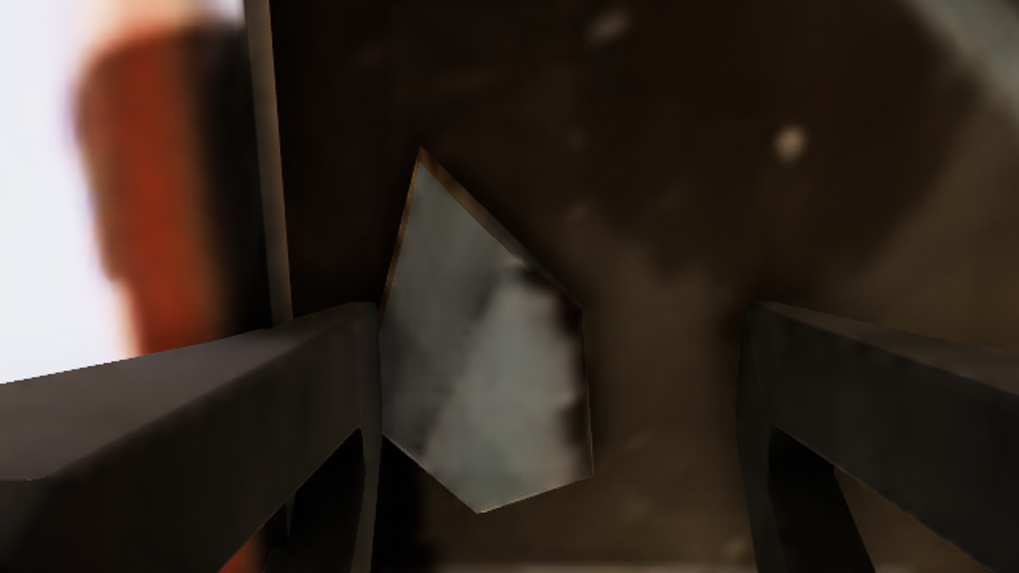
Query: Give the depth of the chip relative to the camera. Use m. No need to be exact.
Result: about 0.12 meters
Query: need width of the chip
Use m. No need to be exact.
Result: about 0.02 meters
